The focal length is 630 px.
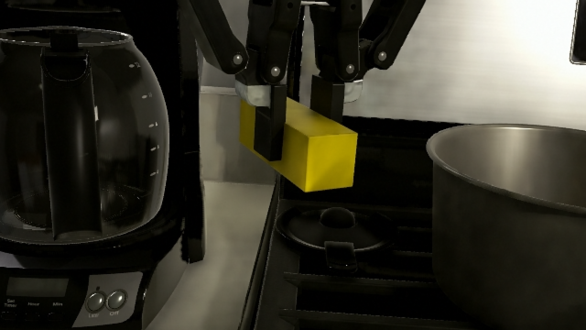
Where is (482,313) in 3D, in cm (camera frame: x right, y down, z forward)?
(11.9, 9.2, 39.1)

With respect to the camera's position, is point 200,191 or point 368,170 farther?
point 368,170

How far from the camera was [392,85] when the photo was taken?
0.57 metres

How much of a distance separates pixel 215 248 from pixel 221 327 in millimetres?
128

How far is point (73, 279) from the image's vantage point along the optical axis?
41.7cm

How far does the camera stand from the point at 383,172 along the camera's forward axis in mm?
622

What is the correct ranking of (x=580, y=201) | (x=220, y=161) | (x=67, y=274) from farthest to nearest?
(x=220, y=161)
(x=580, y=201)
(x=67, y=274)

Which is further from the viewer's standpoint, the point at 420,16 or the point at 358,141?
the point at 358,141

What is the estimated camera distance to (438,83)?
22.59 inches

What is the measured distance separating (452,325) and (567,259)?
0.09 metres

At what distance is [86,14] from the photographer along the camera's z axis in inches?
21.65

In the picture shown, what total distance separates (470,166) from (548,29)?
16.7 cm

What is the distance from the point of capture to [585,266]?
1.134ft

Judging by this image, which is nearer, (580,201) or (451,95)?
(580,201)

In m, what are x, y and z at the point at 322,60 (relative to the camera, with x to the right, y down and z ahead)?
(0.015, -0.053, 0.318)

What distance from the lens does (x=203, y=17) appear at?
264 millimetres

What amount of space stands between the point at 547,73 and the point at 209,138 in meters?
0.36

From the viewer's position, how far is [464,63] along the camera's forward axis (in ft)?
1.87

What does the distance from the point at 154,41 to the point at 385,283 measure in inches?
11.16

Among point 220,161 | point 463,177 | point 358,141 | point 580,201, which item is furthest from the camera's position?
point 220,161

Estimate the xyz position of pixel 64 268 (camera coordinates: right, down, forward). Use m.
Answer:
(-0.154, 0.069, 0.422)

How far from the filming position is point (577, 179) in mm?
499

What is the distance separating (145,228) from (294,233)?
4.72 inches
